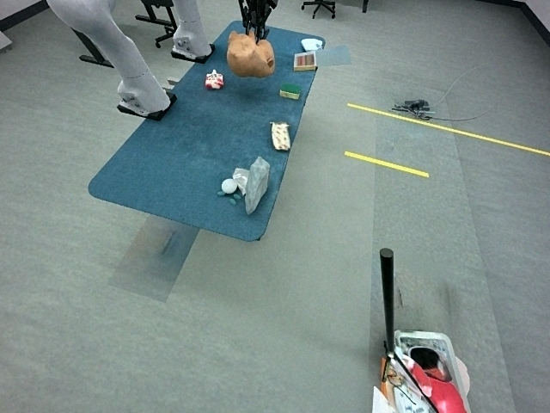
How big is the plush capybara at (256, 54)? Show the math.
Physical span ≈ 19.8 cm
Edge pixels: (226, 54), (273, 54)
Span in the image = 273 - 226 = 47 px
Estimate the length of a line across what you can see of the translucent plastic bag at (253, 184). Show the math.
Physical span ≈ 12.5 cm
Edge pixels: (240, 190), (270, 178)
Span in the image = √((270 - 240)² + (190 - 178)²) = 32 px
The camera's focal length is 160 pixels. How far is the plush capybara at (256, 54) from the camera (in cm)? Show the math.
Depth = focal length · physical span / span in the image = 160 · 19.8 / 47 = 67.4 cm
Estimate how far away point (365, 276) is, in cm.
125.0
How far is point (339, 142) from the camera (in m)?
1.770
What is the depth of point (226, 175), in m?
0.678
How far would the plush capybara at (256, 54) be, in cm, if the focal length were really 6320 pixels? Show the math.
Depth = focal length · physical span / span in the image = 6320 · 19.8 / 47 = 2662.5 cm
